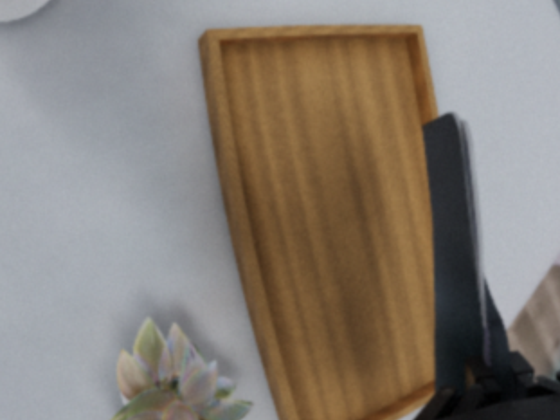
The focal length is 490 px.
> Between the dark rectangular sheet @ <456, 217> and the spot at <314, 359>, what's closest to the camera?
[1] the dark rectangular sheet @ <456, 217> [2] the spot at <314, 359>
[1]
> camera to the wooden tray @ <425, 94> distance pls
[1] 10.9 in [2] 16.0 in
[2]
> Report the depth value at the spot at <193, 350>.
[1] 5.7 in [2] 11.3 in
[2]
